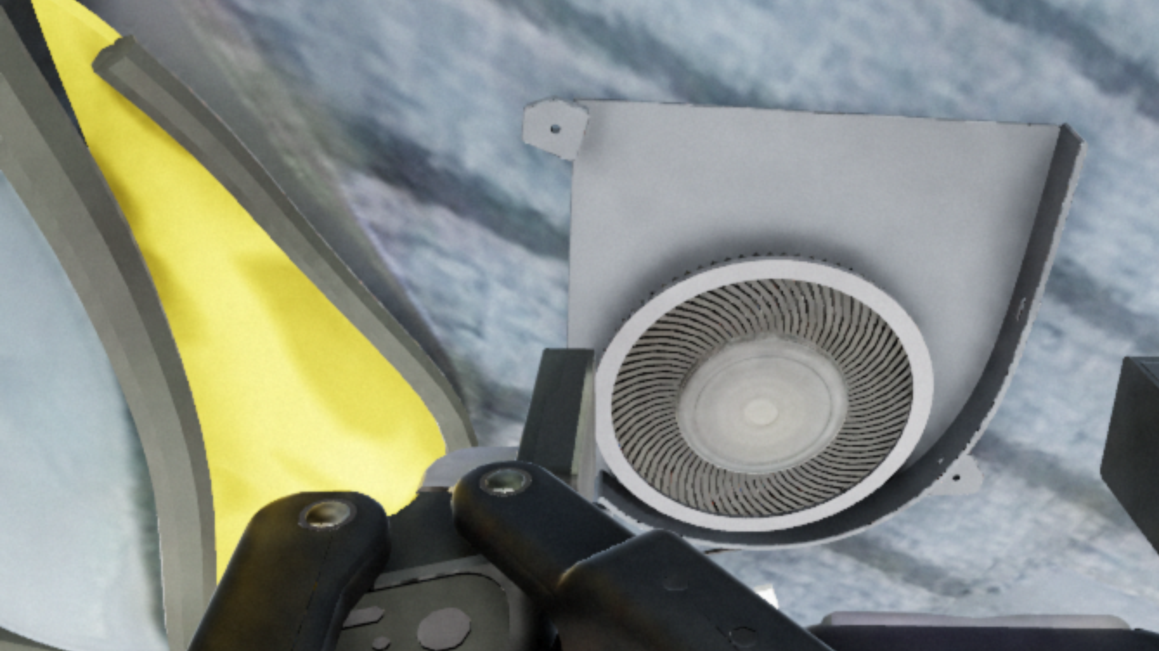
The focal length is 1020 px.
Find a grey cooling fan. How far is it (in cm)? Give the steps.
Pixel: (806, 374)
Edges: (566, 321), (1025, 346)
Size in pixels = √((1025 − 566)² + (346 − 321)²) = 460 px
Real size ≈ 8.2 cm
Distance from the camera = focal length × real size ÷ size in pixels = 1020 × 8.2 ÷ 460 = 18.2 cm
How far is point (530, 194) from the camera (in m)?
0.17
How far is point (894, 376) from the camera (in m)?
0.18
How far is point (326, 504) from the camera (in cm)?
11.0
